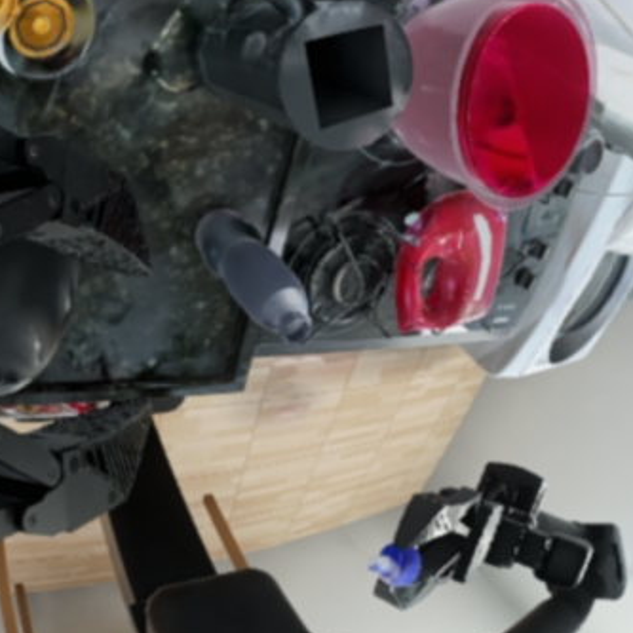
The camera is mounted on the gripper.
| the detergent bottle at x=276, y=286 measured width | 5.4 centimetres |
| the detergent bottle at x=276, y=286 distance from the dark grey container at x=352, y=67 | 18.5 centimetres |
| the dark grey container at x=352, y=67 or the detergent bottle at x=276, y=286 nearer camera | the dark grey container |
